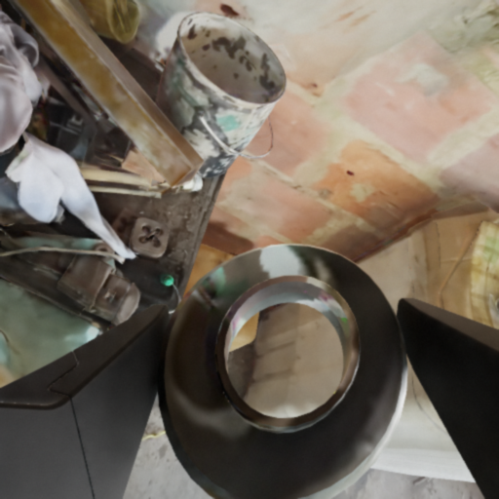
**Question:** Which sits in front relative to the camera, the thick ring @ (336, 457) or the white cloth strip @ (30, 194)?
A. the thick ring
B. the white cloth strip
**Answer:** A

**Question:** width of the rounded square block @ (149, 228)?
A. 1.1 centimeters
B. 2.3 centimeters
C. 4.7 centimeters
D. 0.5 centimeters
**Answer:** C

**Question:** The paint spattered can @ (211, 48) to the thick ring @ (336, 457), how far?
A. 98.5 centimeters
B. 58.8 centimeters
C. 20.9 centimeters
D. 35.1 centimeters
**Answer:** B

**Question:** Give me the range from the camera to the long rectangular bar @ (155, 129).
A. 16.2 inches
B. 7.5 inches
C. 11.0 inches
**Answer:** A

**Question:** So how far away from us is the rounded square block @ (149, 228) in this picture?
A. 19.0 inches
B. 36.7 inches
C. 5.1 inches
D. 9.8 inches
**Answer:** A

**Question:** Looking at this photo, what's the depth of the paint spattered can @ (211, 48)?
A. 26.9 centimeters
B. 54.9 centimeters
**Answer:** B

